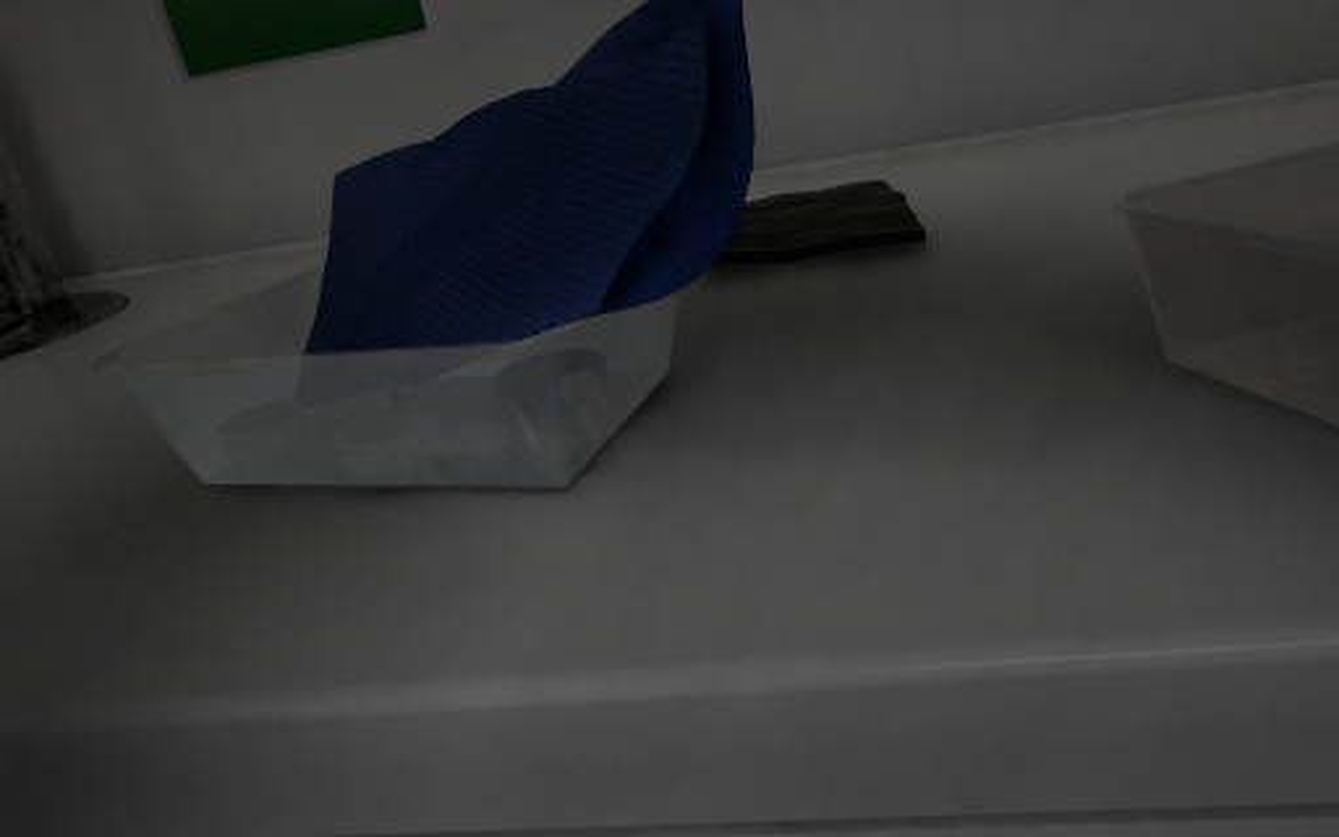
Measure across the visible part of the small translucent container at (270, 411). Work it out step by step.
Actual span ≈ 16.9 cm
Edge pixels: (94, 370), (658, 386)
Span in the image = √((658 − 94)² + (386 − 370)²) = 564 px
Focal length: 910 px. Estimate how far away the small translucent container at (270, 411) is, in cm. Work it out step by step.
Depth = focal length × actual span / span in the image = 910 × 16.9 / 564 = 27.3 cm
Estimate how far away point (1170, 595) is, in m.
0.169
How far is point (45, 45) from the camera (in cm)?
71.6
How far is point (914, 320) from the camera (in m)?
0.333
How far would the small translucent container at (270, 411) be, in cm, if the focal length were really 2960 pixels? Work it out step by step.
Depth = focal length × actual span / span in the image = 2960 × 16.9 / 564 = 88.7 cm
